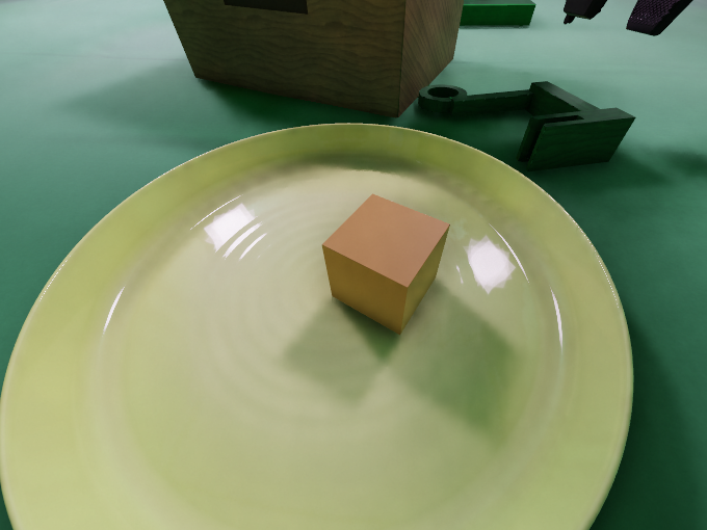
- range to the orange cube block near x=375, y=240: 9.2 cm
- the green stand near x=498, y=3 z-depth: 33.1 cm
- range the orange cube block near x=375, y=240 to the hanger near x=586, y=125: 13.7 cm
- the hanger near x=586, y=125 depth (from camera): 14.3 cm
